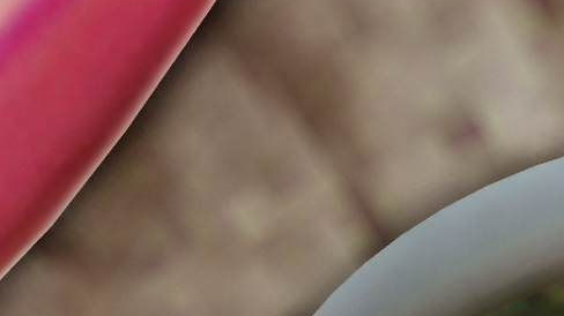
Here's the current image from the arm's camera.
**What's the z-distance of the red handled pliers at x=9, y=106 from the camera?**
6 cm

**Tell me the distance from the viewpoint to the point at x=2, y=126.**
6 cm

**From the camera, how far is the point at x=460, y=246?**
7 cm

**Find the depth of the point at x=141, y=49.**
6 cm

